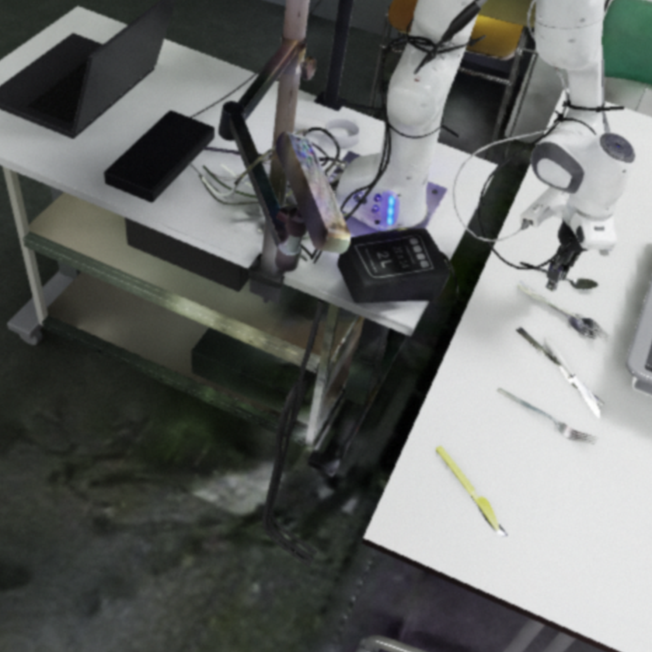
If I'm looking through this camera, how far away is the black box at column 384, row 269? Roughly is fine. Answer: 164 centimeters
If I'm looking through this camera, how far away is the spot at column 447, row 32? Roughly is fine. Answer: 131 centimeters
If I'm looking through this camera, how far away is the spot at column 143, row 251? Roughly is fine. Answer: 210 centimeters
If I'm looking through this camera, how far away is the spot at column 576, row 286? Roughly is fine. Answer: 180 centimeters
If I'm looking through this camera, how far away is the spot at column 310, row 547? Roughly is fine. Answer: 212 centimeters
If I'm looking through this camera, how far away is the spot at column 372, row 275? Roughly is fine. Answer: 163 centimeters
need distance the spot at column 310, row 547 to the black box at column 384, row 269
Roughly is fine. Answer: 84 centimeters
what's the real distance the spot at column 447, row 32 to the spot at column 143, row 251
Roughly is fine. Answer: 106 centimeters
